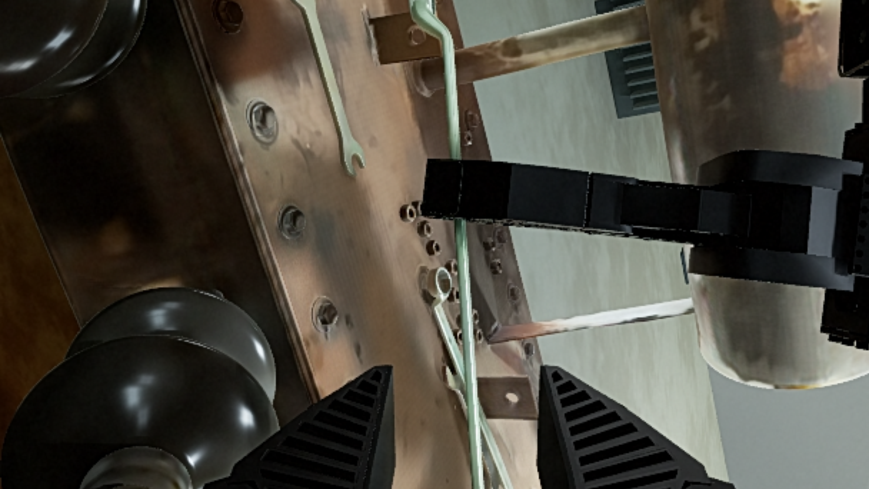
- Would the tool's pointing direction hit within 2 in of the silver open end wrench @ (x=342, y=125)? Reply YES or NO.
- NO.
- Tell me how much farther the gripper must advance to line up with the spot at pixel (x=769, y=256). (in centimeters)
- 12.3 cm.
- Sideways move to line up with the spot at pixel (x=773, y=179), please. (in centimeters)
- 12.8 cm right.
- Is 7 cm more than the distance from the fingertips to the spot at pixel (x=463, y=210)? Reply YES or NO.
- NO.
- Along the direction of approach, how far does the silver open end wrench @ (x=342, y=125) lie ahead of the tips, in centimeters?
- 39.4 cm.
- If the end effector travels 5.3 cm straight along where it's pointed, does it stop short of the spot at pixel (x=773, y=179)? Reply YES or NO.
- YES.
